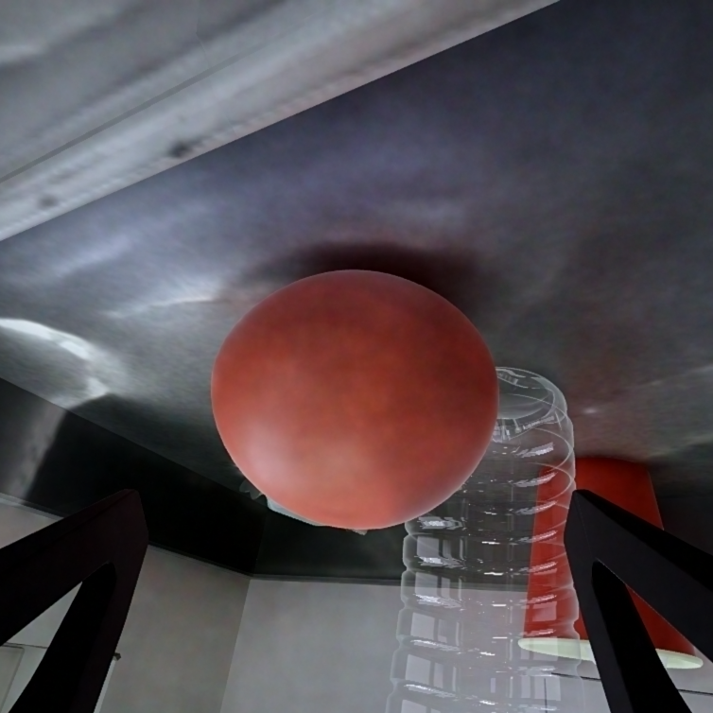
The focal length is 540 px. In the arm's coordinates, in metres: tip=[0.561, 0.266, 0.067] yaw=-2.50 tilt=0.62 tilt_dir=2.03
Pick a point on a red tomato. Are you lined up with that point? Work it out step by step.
Red tomato: pixel (331, 401)
Going straight down, the gripper lands at: (370, 429)
Error right in the picture ≈ -0.009 m
Error up in the picture ≈ 0.004 m
Picture right, in the arm's axes = (cos(yaw), sin(yaw)) = (cos(-2.50), sin(-2.50)) = (-0.801, -0.598)
Picture up, in the arm's axes = (-sin(yaw), cos(yaw)) = (0.598, -0.801)
Move = error right × picture right + error up × picture up = -0.009 × (-0.801, -0.598) + 0.004 × (0.598, -0.801) = (0.010, 0.002) m
Target = tip + move = (0.561, 0.266) + (0.010, 0.002) = (0.571, 0.268) m
Length of the move = √(0.010² + 0.002²) = 0.010 m
Lined up (within 0.02 m)? 0.010 < 0.02, so yes
